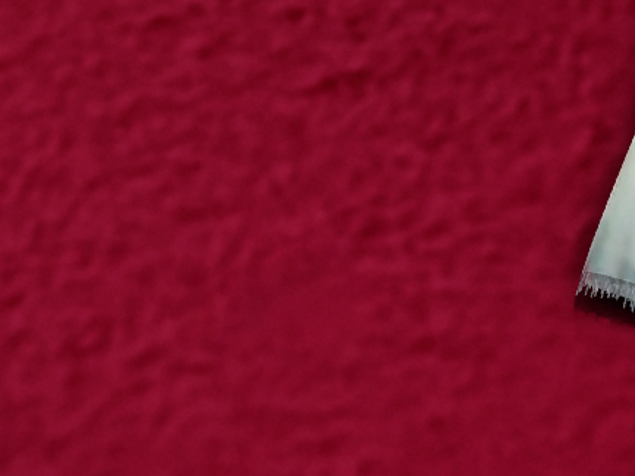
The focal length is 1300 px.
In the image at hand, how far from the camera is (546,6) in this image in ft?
1.134

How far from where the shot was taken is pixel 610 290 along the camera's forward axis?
1.018 ft

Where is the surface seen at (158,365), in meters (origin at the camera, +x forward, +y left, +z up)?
(0.315, 0.038, -0.030)

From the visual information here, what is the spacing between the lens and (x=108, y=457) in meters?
0.308

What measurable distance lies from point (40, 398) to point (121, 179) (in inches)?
2.28

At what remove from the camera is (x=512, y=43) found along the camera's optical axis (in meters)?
0.342

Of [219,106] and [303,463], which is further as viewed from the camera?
[219,106]

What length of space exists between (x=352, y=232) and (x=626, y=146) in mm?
75

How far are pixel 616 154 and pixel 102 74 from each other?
0.135 m

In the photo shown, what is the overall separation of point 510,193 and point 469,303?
3.1 centimetres

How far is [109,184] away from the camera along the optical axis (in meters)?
0.329

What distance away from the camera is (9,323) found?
1.043ft

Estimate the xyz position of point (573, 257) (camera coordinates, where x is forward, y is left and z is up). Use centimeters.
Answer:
(32.3, -6.4, -0.5)

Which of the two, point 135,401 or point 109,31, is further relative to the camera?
point 109,31

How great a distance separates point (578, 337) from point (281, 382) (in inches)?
2.89

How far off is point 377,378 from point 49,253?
0.086m

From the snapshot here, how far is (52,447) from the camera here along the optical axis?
30.8 cm

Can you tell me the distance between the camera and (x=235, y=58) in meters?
0.341

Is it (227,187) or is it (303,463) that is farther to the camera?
(227,187)

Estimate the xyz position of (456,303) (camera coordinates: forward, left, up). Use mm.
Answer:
(319, -34, -16)

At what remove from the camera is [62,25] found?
0.344 meters
